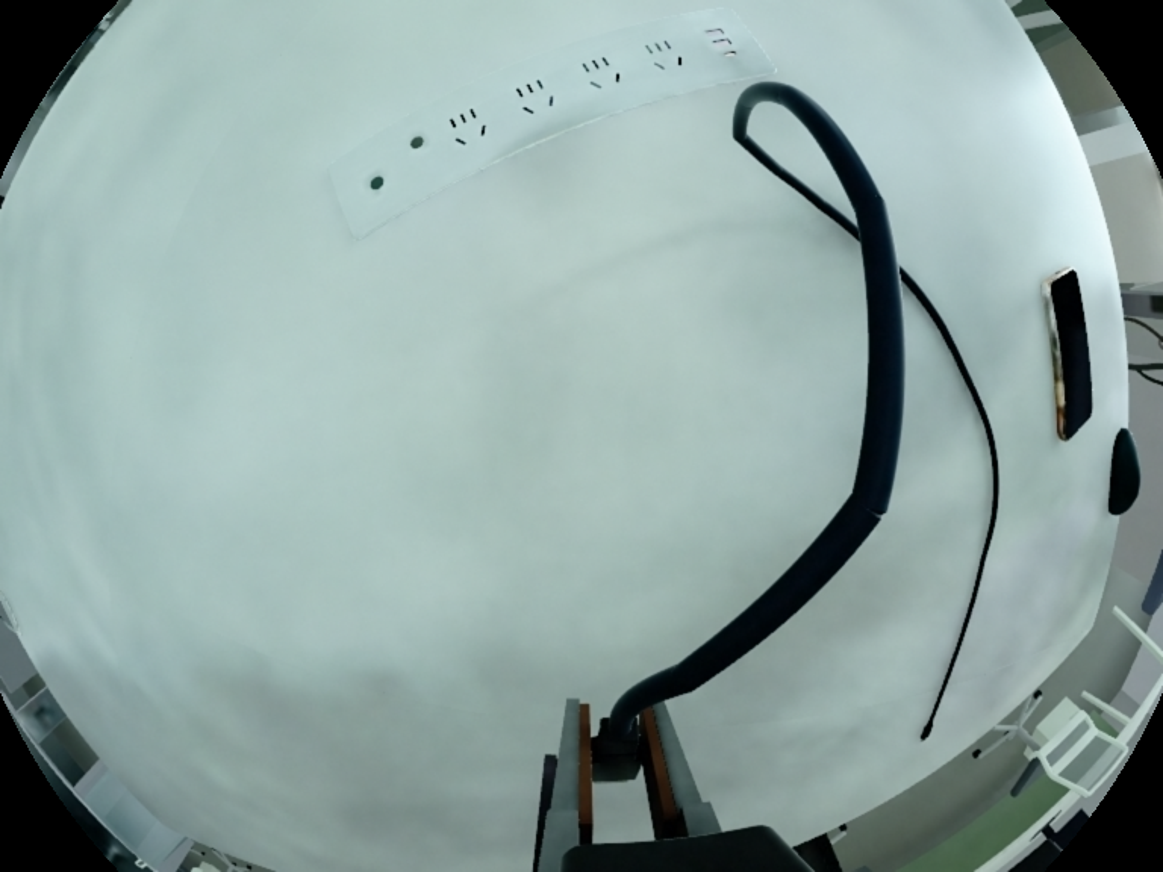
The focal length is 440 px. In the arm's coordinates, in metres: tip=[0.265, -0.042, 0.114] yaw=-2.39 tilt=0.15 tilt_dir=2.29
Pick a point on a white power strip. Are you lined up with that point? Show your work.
White power strip: at (642, 58)
Spot straight below the gripper: (599, 533)
Gap right in the image ≈ 0.026 m
Gap up in the image ≈ 0.284 m
Image right, in the arm's axes = (cos(yaw), sin(yaw)) = (cos(-2.39), sin(-2.39)) = (-0.731, -0.683)
Image up, in the arm's axes = (-sin(yaw), cos(yaw)) = (0.683, -0.731)
Move = gap right × image right + gap up × image up = 0.026 × (-0.731, -0.683) + 0.284 × (0.683, -0.731) = (0.175, -0.225) m
Target = tip + move = (0.265, -0.042) + (0.175, -0.225) = (0.440, -0.267) m
Distance to move = √(0.175² + (-0.225)²) = 0.285 m
Lined up (within 0.02 m)? 0.285 ≥ 0.02, so no
